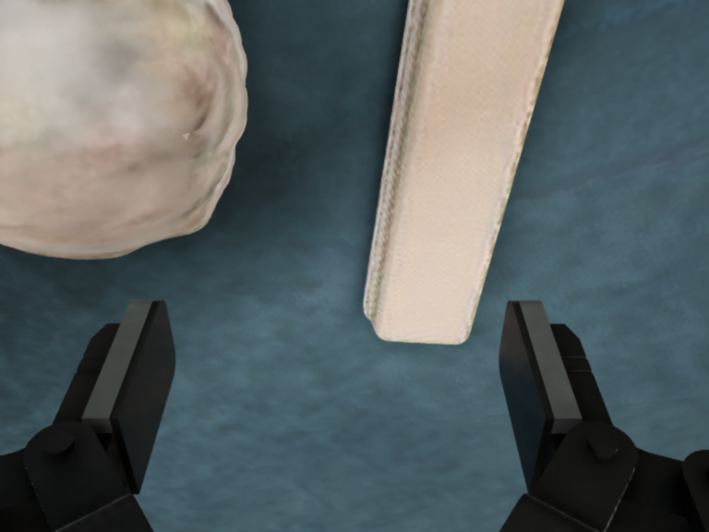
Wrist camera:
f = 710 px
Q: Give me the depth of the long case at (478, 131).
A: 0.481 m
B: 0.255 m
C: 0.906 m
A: B
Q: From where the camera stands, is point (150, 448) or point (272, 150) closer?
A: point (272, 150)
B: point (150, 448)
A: B
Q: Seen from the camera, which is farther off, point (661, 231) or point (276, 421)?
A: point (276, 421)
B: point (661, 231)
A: A
